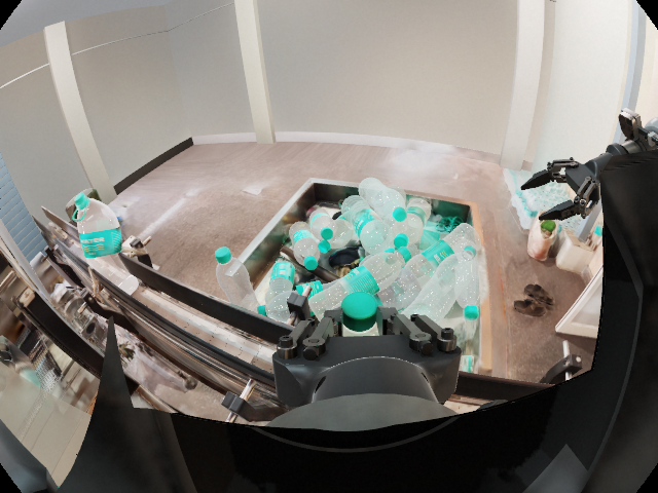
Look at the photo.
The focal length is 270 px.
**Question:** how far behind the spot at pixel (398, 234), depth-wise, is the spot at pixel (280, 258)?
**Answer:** Close to 216mm.

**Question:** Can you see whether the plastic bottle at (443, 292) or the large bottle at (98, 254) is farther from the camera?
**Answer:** My answer is the large bottle.

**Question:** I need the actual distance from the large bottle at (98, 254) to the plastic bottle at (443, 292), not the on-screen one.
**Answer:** Estimated: 809mm.

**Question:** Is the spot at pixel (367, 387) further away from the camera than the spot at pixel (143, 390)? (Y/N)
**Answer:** N.

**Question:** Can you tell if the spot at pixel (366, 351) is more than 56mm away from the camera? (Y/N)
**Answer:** Y.

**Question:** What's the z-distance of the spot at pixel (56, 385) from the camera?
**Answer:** About 492mm.

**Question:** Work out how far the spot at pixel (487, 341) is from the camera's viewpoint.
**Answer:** I'd estimate 424mm.

